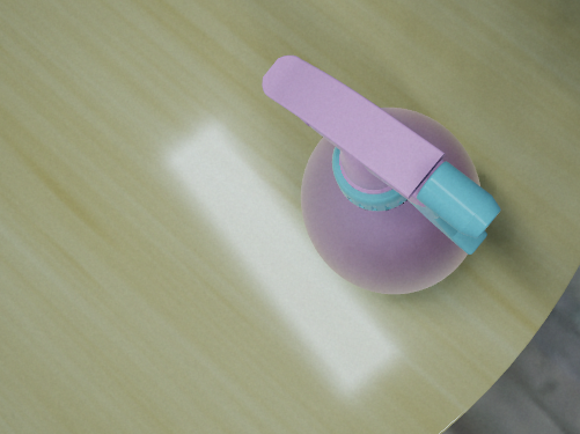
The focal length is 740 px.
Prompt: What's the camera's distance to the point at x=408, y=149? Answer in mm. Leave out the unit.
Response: 187

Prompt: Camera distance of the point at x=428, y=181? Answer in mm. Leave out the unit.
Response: 179

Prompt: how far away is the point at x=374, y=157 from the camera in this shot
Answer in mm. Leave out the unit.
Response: 190

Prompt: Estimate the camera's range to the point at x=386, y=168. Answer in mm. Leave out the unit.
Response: 188

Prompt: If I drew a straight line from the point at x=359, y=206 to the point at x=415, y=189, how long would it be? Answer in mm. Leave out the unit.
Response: 64

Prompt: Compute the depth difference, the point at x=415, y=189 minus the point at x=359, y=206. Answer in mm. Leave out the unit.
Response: -63

